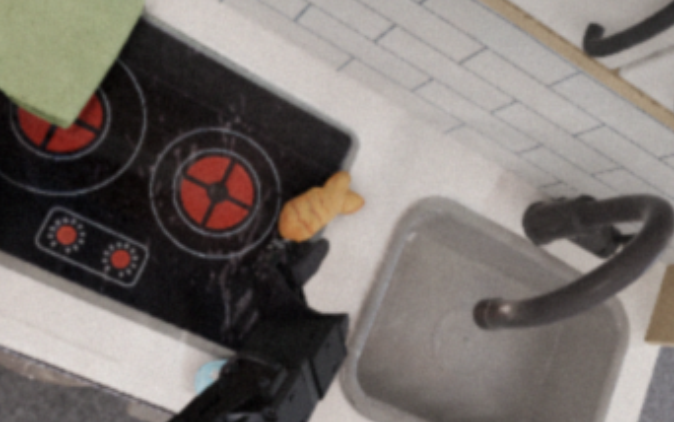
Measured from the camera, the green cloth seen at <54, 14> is 54.9 cm away.
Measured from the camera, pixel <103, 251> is 54.8 cm away.
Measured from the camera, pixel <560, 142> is 57.8 cm away.
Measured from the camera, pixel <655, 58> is 32.6 cm away.
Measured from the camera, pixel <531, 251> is 65.9 cm away.
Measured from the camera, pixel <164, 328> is 55.5 cm away.
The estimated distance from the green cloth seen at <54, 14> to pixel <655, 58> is 39.3 cm.
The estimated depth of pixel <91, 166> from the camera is 55.2 cm.
